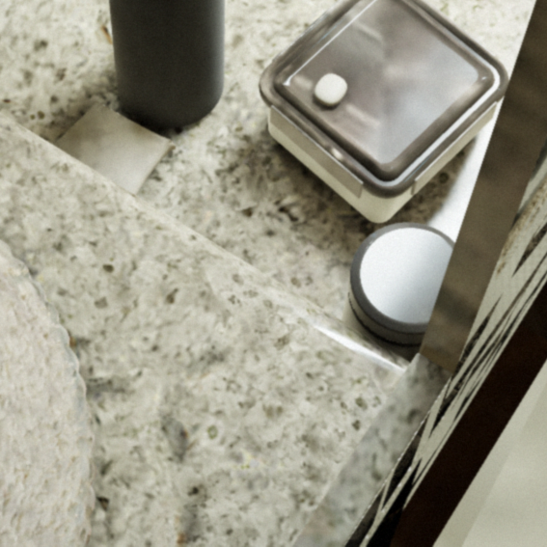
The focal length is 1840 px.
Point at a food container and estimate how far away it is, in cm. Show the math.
Pixel: (398, 107)
Endpoints: (305, 165), (451, 19)
Span in pixels = sqrt((451 - 305)^2 + (165 - 19)^2) = 206 px
Actual span ≈ 12.9 cm
Depth = focal length * actual span / span in pixels = 1840 * 12.9 / 206 = 115.2 cm
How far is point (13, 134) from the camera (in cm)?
105.5
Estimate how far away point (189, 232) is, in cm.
103.5
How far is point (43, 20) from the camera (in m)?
1.222
